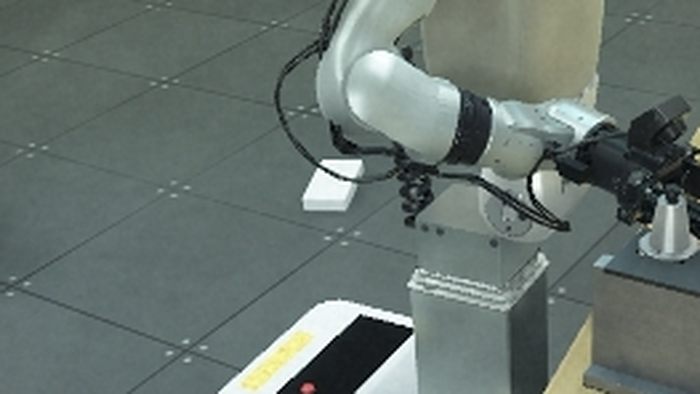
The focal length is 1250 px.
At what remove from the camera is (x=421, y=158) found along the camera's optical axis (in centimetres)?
101.8

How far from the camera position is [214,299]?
2.535m

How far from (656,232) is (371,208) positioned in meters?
1.932

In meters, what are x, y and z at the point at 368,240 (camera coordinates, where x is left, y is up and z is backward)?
(-0.041, -0.095, -2.695)

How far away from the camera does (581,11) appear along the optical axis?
116.2 cm

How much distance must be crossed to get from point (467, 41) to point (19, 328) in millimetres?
1610

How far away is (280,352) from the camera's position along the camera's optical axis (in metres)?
1.642

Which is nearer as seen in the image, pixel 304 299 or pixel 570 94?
pixel 570 94

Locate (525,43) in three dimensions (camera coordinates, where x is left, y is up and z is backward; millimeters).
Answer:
(-157, 135, -1120)

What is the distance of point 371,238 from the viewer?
8.873 feet

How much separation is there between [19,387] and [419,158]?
1.509 metres

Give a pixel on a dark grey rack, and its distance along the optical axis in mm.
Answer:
[664,334], 889 mm

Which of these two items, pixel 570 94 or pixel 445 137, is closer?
pixel 445 137

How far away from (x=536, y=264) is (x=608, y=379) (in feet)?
1.485

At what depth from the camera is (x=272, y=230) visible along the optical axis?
2.776 metres

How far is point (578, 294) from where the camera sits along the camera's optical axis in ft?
7.973

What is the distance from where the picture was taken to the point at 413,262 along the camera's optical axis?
8.521 ft
